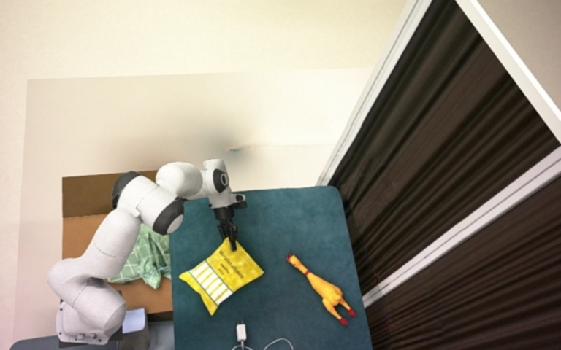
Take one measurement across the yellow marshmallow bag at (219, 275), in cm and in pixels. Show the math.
Physical size ≈ 22.7 cm
Opposite edges: (199, 293), (246, 253)
Size in pixels = √((246 − 199)² + (293 − 253)²) = 62 px
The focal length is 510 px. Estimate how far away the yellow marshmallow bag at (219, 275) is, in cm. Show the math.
Distance = focal length × physical size / size in pixels = 510 × 22.7 / 62 = 186.7 cm
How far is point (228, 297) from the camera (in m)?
1.898
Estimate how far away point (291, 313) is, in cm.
190.8
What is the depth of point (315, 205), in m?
2.126
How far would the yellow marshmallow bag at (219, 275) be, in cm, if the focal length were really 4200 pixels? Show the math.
Distance = focal length × physical size / size in pixels = 4200 × 22.7 / 62 = 1537.7 cm
